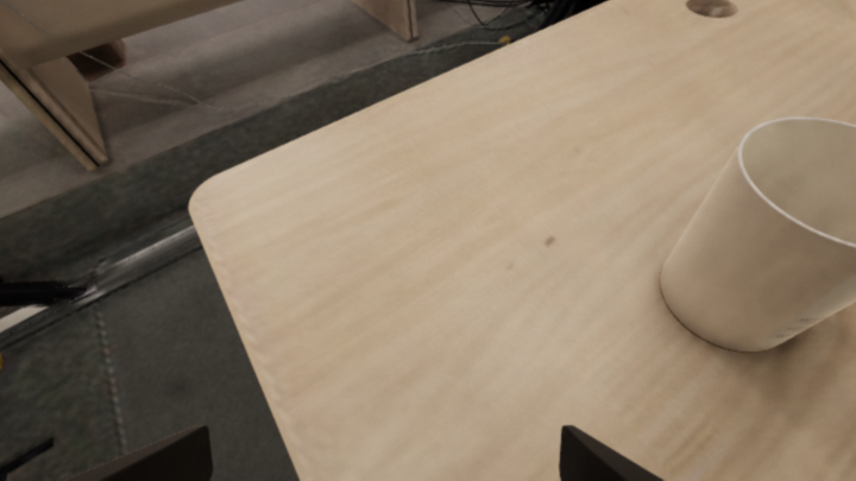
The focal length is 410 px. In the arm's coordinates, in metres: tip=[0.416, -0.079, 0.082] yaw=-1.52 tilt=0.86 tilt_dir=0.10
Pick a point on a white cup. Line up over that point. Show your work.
White cup: at (791, 201)
Going straight down, the gripper lands: below the image
Offset right in the image ≈ 0.193 m
Offset up in the image ≈ 0.119 m
Image right, in the arm's axes = (cos(yaw), sin(yaw)) = (cos(-1.52), sin(-1.52)) = (0.051, -0.999)
Image up, in the arm's axes = (-sin(yaw), cos(yaw)) = (0.999, 0.051)
Move = offset right * image right + offset up * image up = 0.193 * (0.051, -0.999) + 0.119 * (0.999, 0.051) = (0.129, -0.187) m
Target = tip + move = (0.416, -0.079) + (0.129, -0.187) = (0.545, -0.266) m
Length of the move = sqrt(0.129^2 + (-0.187)^2) = 0.227 m
Lined up to begin with (within 0.02 m)? 0.227 >= 0.02, so no
